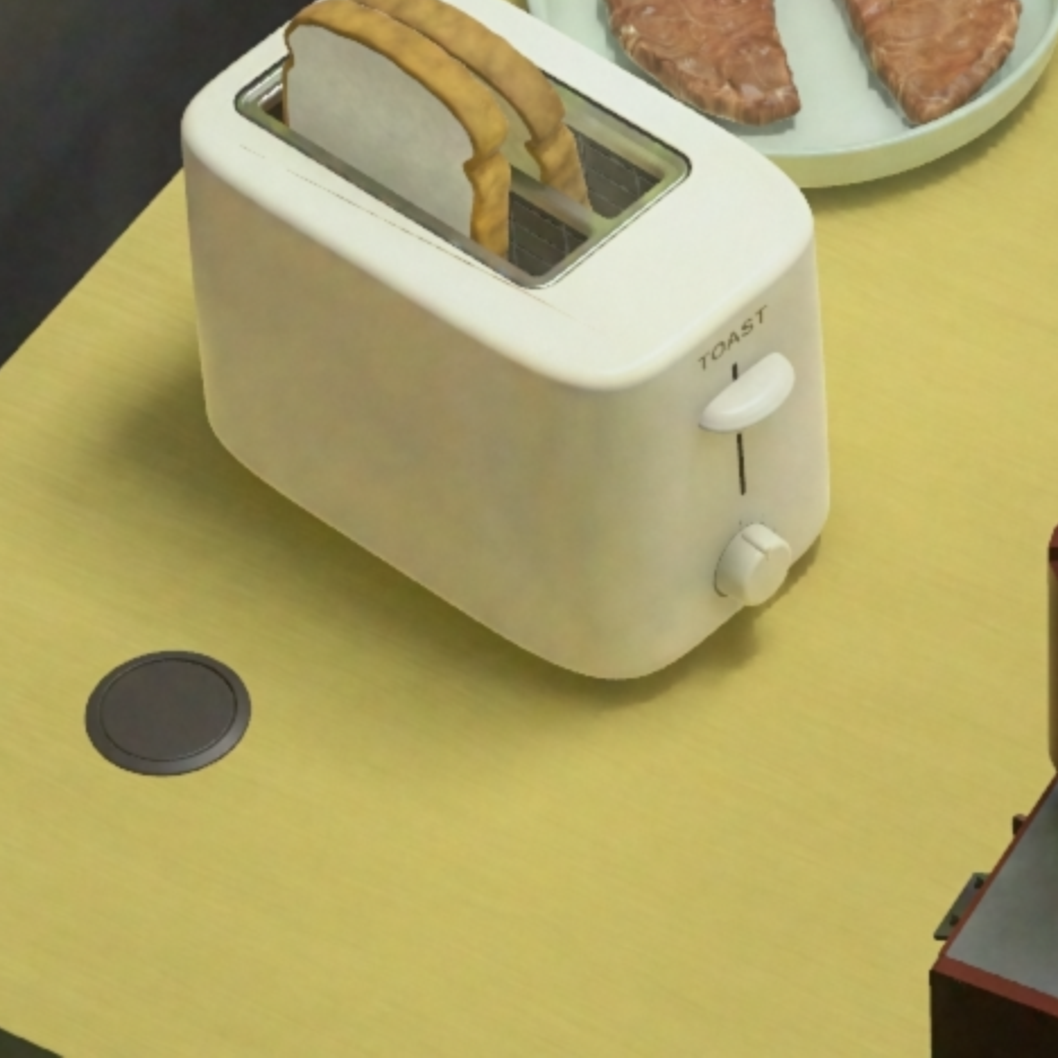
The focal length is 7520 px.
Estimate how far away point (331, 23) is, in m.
2.595
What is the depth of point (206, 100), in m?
2.640
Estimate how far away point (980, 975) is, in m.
2.072
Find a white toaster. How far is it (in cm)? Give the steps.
Pixel: (584, 441)
Opposite edges: (186, 108), (825, 519)
Span in pixels = √((825 - 186)² + (519 - 108)²) = 760 px
Physical span ≈ 26.9 cm
Depth = focal length × physical span / span in pixels = 7520 × 26.9 / 760 = 266.2 cm
